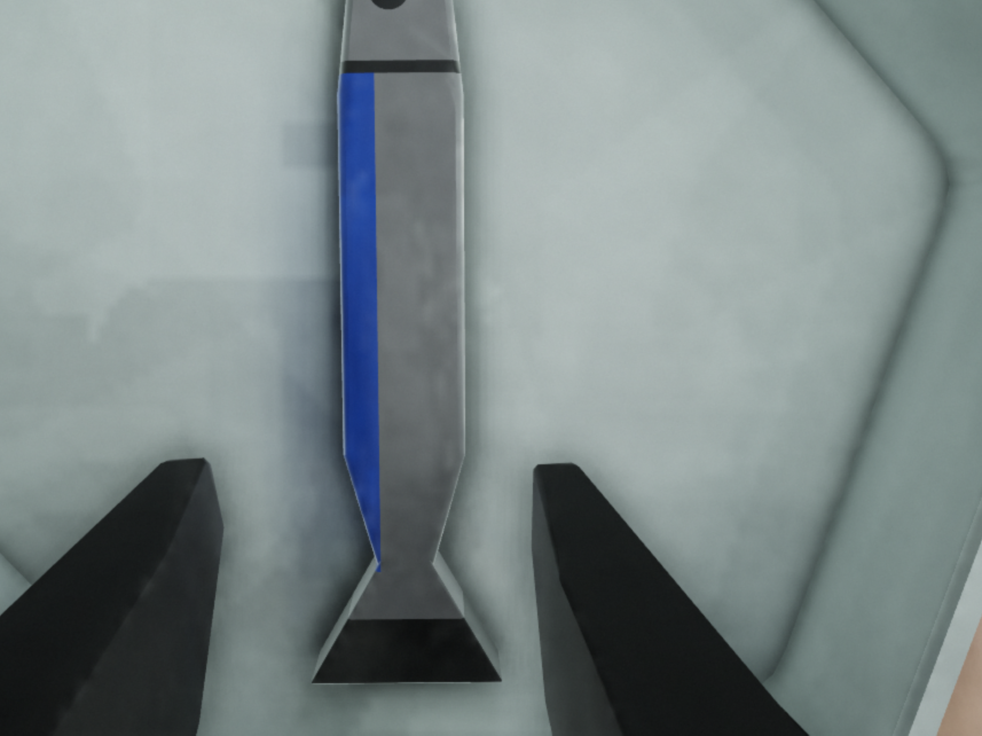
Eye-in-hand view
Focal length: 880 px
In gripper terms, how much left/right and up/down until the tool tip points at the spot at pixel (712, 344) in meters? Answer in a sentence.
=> Getting the TCP in line with the spot at pixel (712, 344) takes 0.034m right and 0.009m up.
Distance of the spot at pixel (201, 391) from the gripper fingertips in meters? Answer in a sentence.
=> Right now, the spot at pixel (201, 391) is 0.025m from the gripper tips.
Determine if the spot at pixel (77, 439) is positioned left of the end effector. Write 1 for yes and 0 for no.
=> 1
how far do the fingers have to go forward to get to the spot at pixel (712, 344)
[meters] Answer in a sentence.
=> The forward offset of the spot at pixel (712, 344) from the gripper's fingertips along the approach axis is 0.015m.
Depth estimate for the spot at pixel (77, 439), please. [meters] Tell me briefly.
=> The spot at pixel (77, 439) is at a depth of 0.096m.
